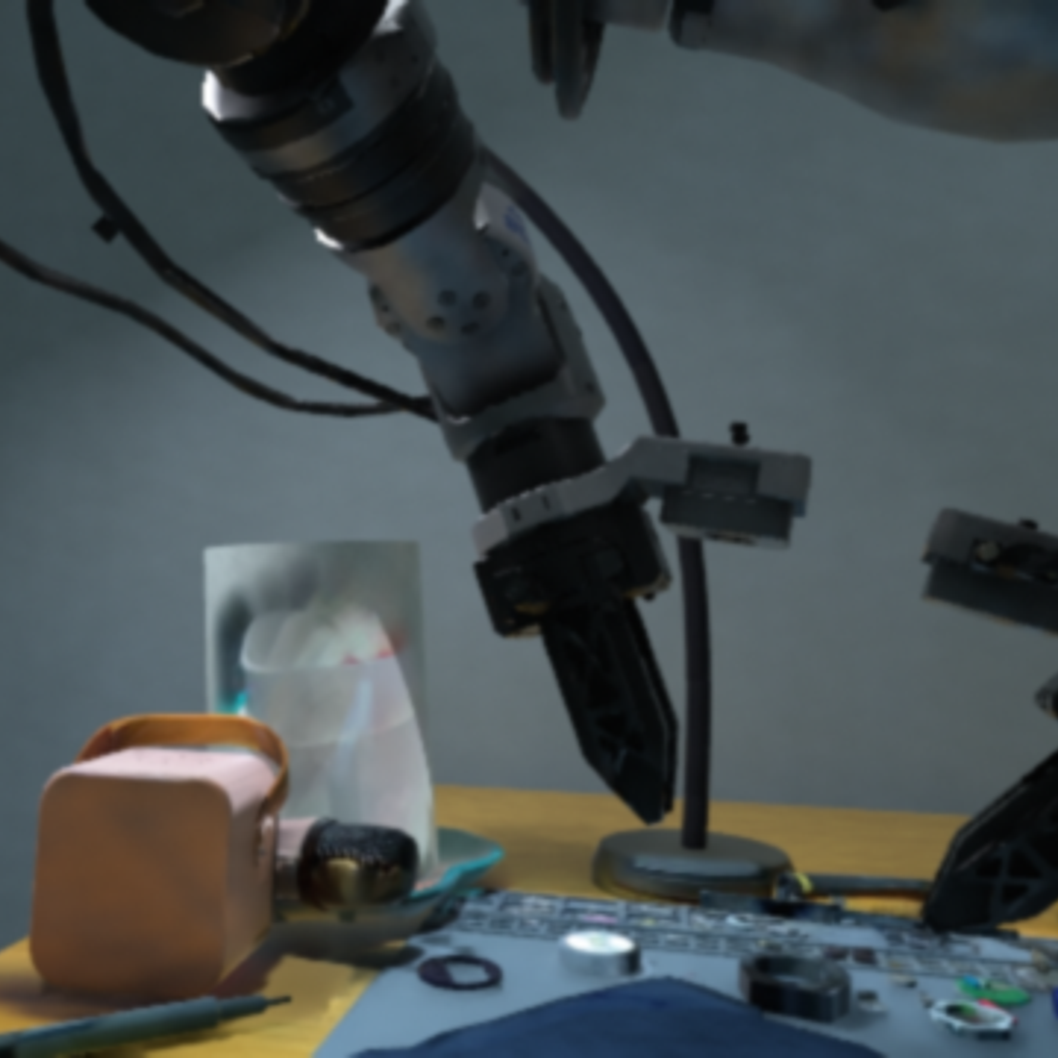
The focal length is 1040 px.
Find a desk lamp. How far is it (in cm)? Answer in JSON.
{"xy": [692, 856], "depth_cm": 55.4}
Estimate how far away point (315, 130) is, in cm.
27.7
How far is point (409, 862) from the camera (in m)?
0.44
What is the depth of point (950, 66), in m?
0.20
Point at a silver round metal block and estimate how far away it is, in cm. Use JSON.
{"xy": [583, 947], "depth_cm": 43.3}
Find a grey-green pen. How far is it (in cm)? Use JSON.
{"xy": [66, 1033], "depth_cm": 33.5}
